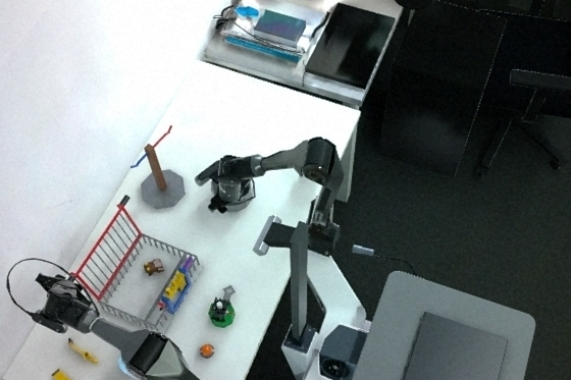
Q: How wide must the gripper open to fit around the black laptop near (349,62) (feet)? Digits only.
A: 0.7
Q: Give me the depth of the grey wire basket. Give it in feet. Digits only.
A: 6.3
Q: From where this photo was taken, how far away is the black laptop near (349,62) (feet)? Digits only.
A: 7.7
